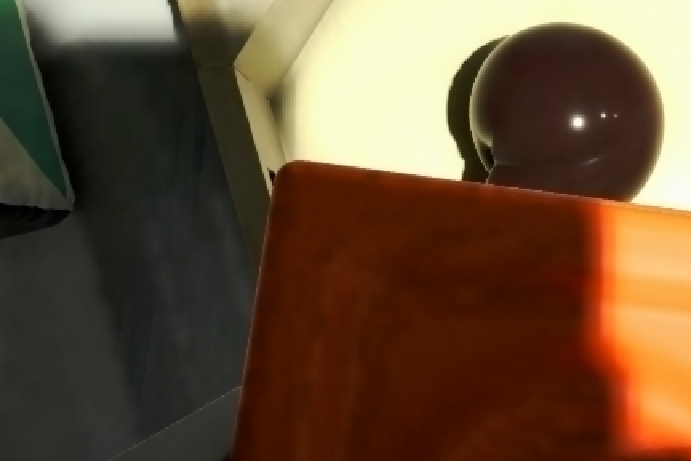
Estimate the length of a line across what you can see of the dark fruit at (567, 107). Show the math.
Actual size ~ 4.8 cm
Endpoints: (472, 95), (665, 121)
Size in the image = sqrt((665 - 472)**2 + (121 - 95)**2) = 195 px
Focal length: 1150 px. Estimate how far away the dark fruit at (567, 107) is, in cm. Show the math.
Depth = focal length * actual size / size in the image = 1150 * 4.8 / 195 = 28.3 cm
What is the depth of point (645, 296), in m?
0.086
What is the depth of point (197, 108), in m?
0.323
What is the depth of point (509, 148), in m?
0.276
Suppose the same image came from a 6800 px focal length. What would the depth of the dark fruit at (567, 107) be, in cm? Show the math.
Depth = focal length * actual size / size in the image = 6800 * 4.8 / 195 = 167.4 cm
